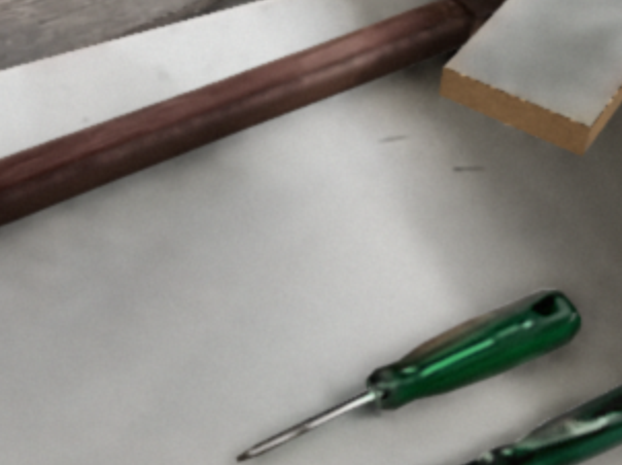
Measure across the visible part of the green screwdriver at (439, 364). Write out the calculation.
True span ≈ 15.4 cm
Edge pixels: (282, 430), (576, 308)
Span in pixels = √((576 - 282)² + (430 - 308)²) = 318 px
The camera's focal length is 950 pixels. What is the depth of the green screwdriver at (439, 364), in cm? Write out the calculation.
Depth = focal length · true span / span in pixels = 950 · 15.4 / 318 = 46.0 cm
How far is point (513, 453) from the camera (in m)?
0.42
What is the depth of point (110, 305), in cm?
50.2
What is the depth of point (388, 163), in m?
0.56
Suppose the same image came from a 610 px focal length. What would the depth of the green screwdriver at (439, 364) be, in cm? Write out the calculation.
Depth = focal length · true span / span in pixels = 610 · 15.4 / 318 = 29.5 cm
